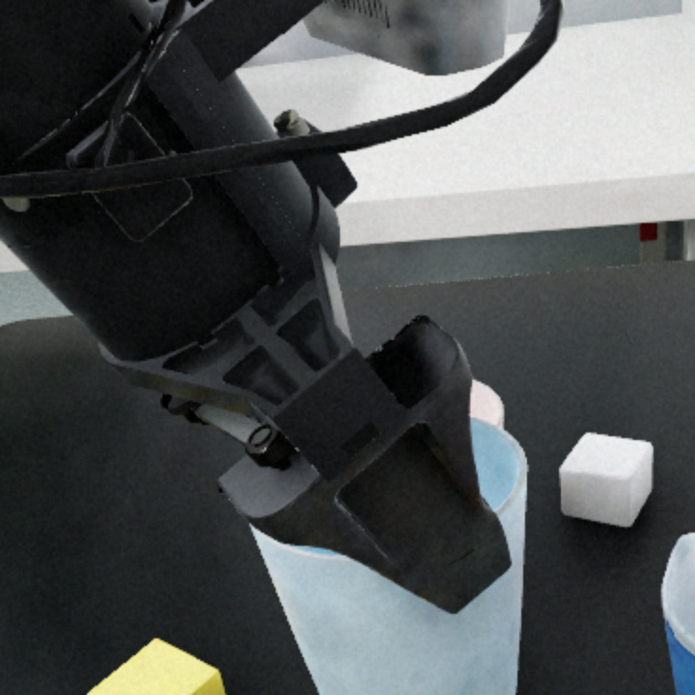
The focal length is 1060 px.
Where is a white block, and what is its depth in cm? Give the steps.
Position in the image: (599, 459)
Endpoints: (599, 520), (612, 436)
Apparent span = √((612 - 599)² + (520 - 436)²) = 85 px
Actual span ≈ 4.0 cm
Depth = focal length × actual span / apparent span = 1060 × 4.0 / 85 = 49.9 cm
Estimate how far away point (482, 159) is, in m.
0.84
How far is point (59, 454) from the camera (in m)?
0.61
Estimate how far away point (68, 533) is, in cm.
53.4
